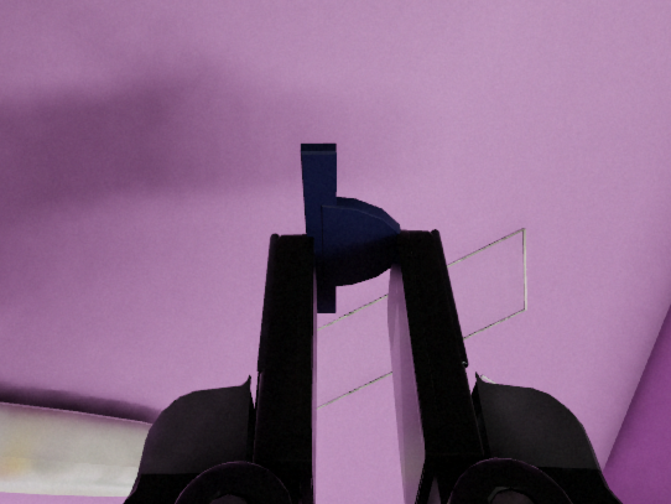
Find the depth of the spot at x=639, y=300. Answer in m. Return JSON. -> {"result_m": 0.320}
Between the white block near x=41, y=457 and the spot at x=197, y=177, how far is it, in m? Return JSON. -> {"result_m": 0.116}
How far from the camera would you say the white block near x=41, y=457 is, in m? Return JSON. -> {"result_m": 0.200}
